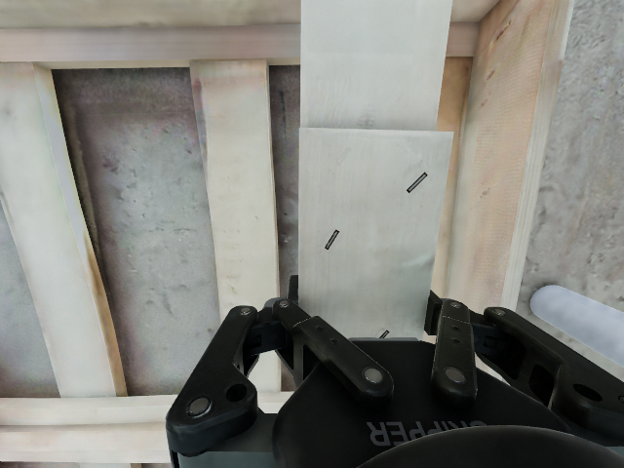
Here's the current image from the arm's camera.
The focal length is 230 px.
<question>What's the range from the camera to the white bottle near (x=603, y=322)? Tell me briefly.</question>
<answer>Maybe 25.9 cm.</answer>
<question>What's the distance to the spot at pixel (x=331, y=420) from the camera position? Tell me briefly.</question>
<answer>6.2 cm or so.</answer>
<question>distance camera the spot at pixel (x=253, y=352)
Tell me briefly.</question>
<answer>10.8 cm, roughly.</answer>
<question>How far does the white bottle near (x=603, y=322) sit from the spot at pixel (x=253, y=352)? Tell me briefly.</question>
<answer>Approximately 39.4 cm.</answer>
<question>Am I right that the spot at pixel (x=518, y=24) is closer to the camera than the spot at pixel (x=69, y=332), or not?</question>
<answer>Yes.</answer>
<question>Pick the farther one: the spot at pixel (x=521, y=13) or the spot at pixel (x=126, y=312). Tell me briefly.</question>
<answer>Probably the spot at pixel (x=126, y=312).</answer>
